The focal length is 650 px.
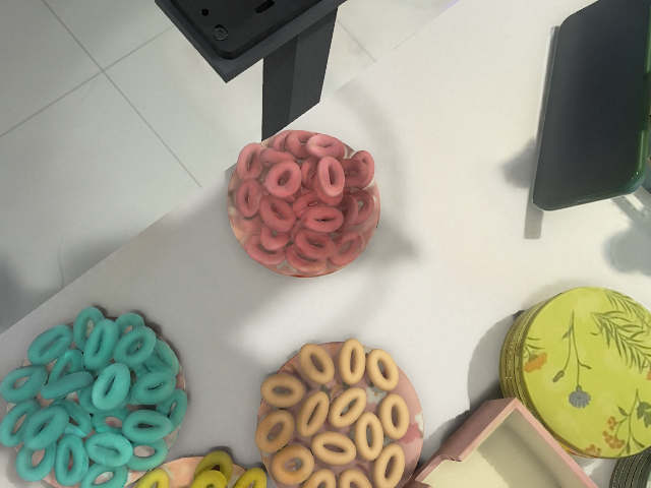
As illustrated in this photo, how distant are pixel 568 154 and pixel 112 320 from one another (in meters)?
0.31

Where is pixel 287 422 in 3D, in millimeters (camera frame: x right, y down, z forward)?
(-22, 104, 383)

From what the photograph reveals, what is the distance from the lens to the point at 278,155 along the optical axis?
41.6cm

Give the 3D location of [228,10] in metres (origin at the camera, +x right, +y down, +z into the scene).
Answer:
(-0.065, -0.157, 0.440)

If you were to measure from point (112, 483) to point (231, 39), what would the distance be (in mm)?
284

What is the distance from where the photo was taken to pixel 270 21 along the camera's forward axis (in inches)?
17.35

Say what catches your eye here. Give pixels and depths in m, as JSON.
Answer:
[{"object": "piled pink hair tie", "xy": [247, 187], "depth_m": 0.418}, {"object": "teal ring", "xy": [58, 343], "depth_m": 0.381}, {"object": "yellow-orange hair tie", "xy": [351, 451], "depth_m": 0.382}]

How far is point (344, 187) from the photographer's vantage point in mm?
425

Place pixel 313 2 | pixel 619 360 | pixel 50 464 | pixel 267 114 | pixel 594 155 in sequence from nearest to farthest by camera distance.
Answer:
1. pixel 50 464
2. pixel 619 360
3. pixel 594 155
4. pixel 313 2
5. pixel 267 114

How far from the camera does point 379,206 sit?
43.4 cm

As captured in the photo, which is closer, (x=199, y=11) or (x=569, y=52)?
(x=199, y=11)

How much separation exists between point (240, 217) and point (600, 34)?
0.28 meters

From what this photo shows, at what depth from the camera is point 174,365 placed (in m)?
0.39

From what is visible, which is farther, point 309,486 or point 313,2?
point 313,2

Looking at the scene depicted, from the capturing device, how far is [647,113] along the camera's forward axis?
399 millimetres

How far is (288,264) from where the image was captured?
41.7 cm

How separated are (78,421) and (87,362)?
3.4 centimetres

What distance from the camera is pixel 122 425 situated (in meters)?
0.37
